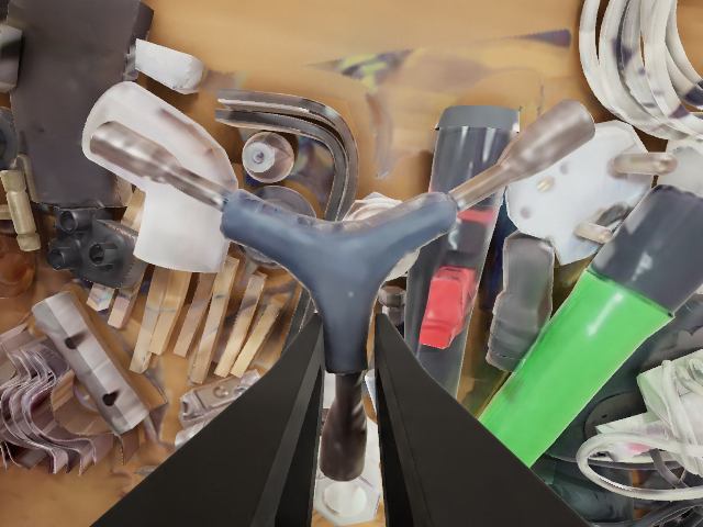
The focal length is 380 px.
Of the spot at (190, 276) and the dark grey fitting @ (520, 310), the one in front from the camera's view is the dark grey fitting @ (520, 310).
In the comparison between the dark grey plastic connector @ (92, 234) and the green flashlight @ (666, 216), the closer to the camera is the green flashlight.
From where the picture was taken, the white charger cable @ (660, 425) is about 15 centimetres away.
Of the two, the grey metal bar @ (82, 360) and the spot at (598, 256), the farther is the grey metal bar @ (82, 360).
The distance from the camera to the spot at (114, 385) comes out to 18 centimetres.
